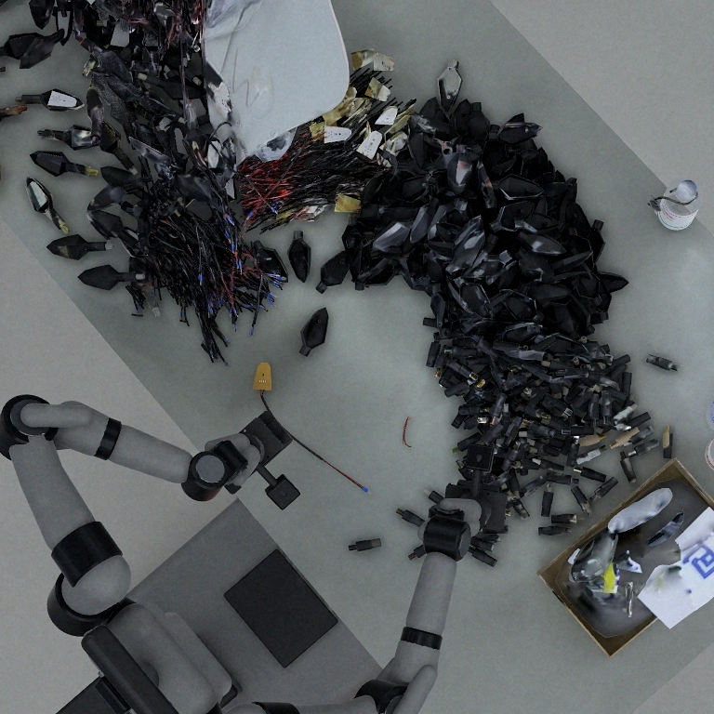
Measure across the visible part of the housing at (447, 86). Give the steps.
Actual span ≈ 8.6 cm
Edge pixels: (441, 106), (457, 60)
Span in the image = sqrt((457 - 441)^2 + (106 - 60)^2) = 49 px
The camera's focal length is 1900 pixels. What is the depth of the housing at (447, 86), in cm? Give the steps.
Distance = focal length * actual span / span in the image = 1900 * 8.6 / 49 = 333.5 cm
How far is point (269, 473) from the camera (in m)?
3.054
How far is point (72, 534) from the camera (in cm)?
274.6
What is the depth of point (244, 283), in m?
3.366
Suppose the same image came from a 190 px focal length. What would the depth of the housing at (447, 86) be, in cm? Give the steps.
Distance = focal length * actual span / span in the image = 190 * 8.6 / 49 = 33.3 cm
